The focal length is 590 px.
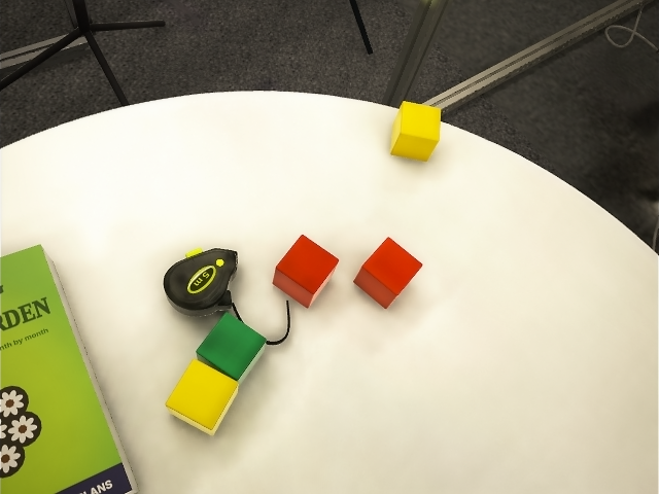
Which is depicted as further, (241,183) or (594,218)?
(594,218)

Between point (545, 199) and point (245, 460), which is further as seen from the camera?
point (545, 199)

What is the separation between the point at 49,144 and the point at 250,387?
36.6 cm

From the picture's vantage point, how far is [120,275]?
630 mm

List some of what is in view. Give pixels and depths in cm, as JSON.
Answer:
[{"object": "yellow cube", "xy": [418, 124], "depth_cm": 71.4}, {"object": "green cube", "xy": [217, 349], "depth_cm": 56.5}]

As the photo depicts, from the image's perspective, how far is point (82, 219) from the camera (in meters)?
0.648

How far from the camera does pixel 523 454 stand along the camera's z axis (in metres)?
0.623

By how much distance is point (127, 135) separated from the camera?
70.0 cm

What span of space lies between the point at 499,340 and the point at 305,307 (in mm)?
227

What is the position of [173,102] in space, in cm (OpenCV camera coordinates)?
(-19.4, -18.0, 72.9)

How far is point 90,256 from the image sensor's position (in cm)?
63.2

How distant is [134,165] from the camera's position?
2.248 ft

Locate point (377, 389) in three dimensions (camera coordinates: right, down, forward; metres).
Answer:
(0.051, 0.152, 0.625)

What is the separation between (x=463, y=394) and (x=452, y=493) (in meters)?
0.102

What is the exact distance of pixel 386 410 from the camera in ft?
2.027

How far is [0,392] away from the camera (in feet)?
1.718

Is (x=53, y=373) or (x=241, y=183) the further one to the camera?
(x=241, y=183)

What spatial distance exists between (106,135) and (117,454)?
371 millimetres
